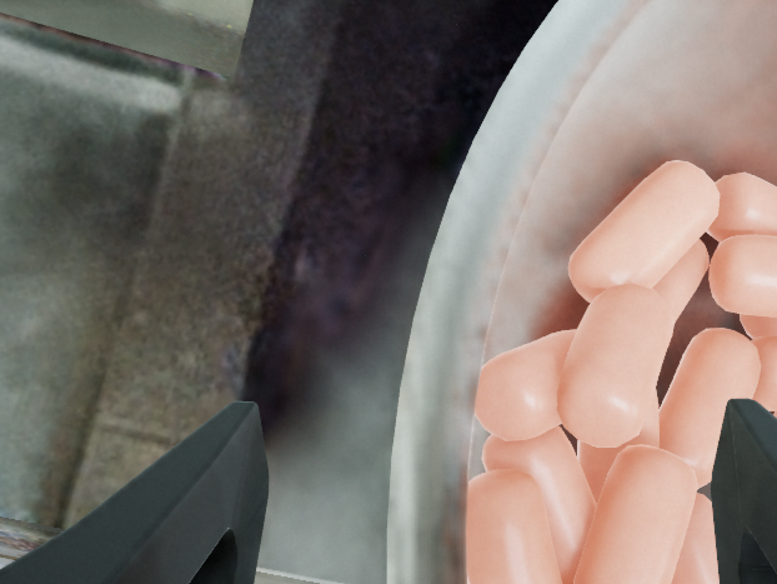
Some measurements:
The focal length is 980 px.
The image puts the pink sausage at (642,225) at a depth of 22 centimetres.
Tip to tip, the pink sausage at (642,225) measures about 4 centimetres.
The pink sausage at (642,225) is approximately 2 centimetres in width.
